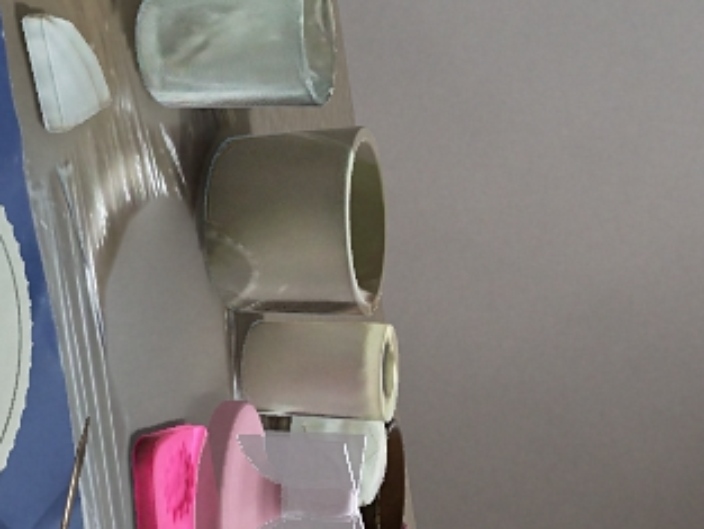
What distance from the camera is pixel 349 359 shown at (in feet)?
1.494

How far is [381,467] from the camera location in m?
0.547

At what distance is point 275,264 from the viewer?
1.358 ft

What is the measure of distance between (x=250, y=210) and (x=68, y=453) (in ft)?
0.518

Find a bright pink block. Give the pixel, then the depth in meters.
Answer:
[172,462], 0.358 meters

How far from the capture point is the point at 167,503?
354mm

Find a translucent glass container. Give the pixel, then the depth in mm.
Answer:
[257,28], 333 mm

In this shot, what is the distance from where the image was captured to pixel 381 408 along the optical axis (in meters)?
0.457

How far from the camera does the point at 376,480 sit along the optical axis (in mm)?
539

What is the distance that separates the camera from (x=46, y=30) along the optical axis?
10.61 inches

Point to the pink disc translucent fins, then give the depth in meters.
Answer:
(268, 500), 0.406 meters

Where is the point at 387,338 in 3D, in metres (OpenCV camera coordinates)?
(0.018, 0.040, 0.468)

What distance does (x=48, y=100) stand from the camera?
0.278m

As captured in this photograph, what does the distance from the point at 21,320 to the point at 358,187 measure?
30.8cm

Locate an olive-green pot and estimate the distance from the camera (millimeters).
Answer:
(282,257), 412 millimeters

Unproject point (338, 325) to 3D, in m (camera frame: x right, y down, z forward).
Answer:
(-0.008, 0.033, 0.474)
